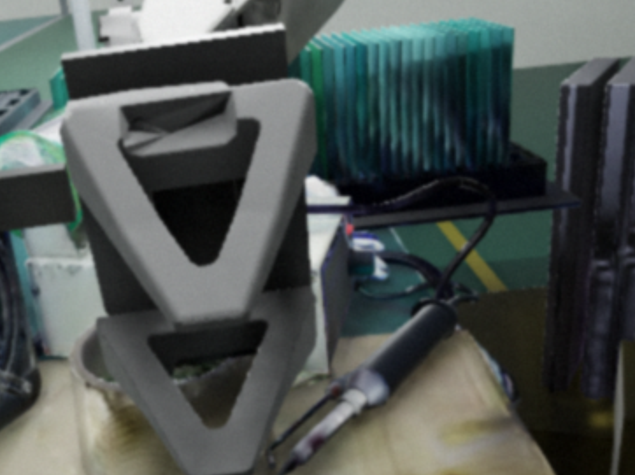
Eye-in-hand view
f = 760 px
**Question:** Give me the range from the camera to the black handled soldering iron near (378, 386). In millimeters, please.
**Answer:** 410 millimeters.

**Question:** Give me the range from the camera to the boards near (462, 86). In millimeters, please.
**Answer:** 671 millimeters.

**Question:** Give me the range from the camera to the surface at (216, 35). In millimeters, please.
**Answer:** 218 millimeters.

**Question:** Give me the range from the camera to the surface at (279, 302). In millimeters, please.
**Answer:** 232 millimeters.

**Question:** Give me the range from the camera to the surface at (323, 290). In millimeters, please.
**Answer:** 429 millimeters.

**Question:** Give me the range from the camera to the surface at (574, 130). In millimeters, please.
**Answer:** 1100 millimeters.

